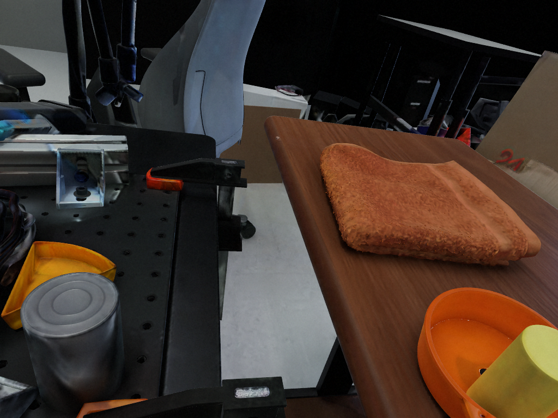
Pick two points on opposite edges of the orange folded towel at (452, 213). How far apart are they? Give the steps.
True size ≈ 17.6 cm
Edges: (327, 193), (527, 226)
Size in the image = sqrt((527 - 327)^2 + (226 - 193)^2) = 203 px
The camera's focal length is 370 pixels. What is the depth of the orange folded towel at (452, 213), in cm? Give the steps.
Depth = focal length * true size / size in the image = 370 * 17.6 / 203 = 32.1 cm
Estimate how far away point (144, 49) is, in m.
1.31
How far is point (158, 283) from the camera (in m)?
0.29
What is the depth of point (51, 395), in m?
0.19
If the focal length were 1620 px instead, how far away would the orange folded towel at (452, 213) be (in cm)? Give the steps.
Depth = focal length * true size / size in the image = 1620 * 17.6 / 203 = 140.5 cm
